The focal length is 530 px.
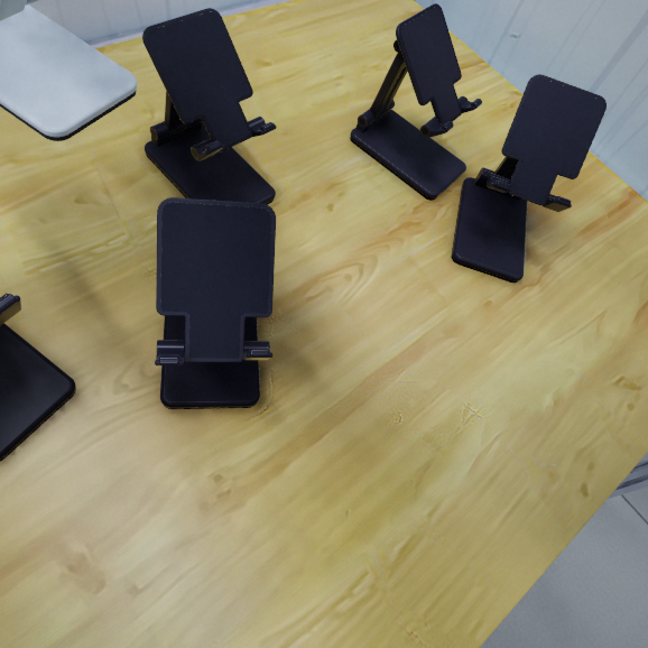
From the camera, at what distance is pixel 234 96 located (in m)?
0.41

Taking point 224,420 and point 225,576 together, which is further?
point 224,420

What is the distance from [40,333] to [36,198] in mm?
125

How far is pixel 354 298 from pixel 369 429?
113 mm

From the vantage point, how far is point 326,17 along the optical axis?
0.64 m

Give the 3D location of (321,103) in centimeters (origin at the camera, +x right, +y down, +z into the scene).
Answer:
(-0.3, -23.3, 55.9)

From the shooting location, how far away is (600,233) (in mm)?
552

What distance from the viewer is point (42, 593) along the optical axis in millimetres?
304

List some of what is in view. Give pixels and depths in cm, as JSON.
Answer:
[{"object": "black phone stand", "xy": [422, 62], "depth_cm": 45.4}]

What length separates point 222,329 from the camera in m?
0.32

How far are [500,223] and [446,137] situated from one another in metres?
0.13

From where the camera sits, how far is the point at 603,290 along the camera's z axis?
1.684ft

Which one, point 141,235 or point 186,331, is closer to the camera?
point 186,331

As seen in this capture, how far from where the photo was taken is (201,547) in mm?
333

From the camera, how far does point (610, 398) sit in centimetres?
45.4

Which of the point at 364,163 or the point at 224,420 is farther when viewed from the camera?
the point at 364,163

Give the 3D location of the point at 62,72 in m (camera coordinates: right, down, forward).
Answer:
(-0.147, -0.142, 0.296)

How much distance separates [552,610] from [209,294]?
1107mm
